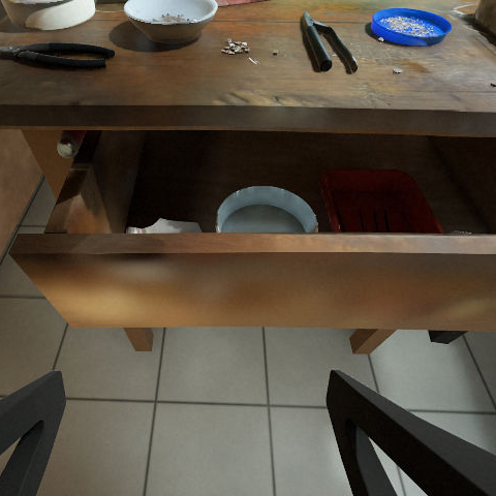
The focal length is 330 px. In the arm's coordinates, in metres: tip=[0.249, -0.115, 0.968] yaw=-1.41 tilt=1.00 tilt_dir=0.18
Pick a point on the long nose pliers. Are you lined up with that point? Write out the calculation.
Long nose pliers: pixel (310, 32)
Spot straight below the gripper: (208, 480)
Offset right in the image ≈ 0.115 m
Offset up in the image ≈ 0.365 m
Image right, in the arm's axes = (cos(yaw), sin(yaw)) = (cos(-1.41), sin(-1.41)) = (0.160, -0.987)
Image up, in the arm's axes = (-sin(yaw), cos(yaw)) = (0.987, 0.160)
Move = offset right × image right + offset up × image up = 0.115 × (0.160, -0.987) + 0.365 × (0.987, 0.160) = (0.379, -0.055) m
New position = tip + move = (0.249, -0.115) + (0.379, -0.055) = (0.628, -0.170) m
Distance to move = √(0.379² + (-0.055)²) = 0.383 m
Lined up (within 0.02 m)? 0.383 ≥ 0.02, so no
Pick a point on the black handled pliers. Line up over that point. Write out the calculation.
Black handled pliers: pixel (30, 50)
Spot straight below the gripper: (208, 480)
Offset right in the image ≈ -0.176 m
Offset up in the image ≈ 0.332 m
Image right, in the arm's axes = (cos(yaw), sin(yaw)) = (cos(-1.41), sin(-1.41)) = (0.160, -0.987)
Image up, in the arm's axes = (-sin(yaw), cos(yaw)) = (0.987, 0.160)
Move = offset right × image right + offset up × image up = -0.176 × (0.160, -0.987) + 0.332 × (0.987, 0.160) = (0.300, 0.227) m
New position = tip + move = (0.249, -0.115) + (0.300, 0.227) = (0.549, 0.112) m
Distance to move = √(0.300² + 0.227²) = 0.376 m
Lined up already (within 0.02 m)? 0.376 ≥ 0.02, so no
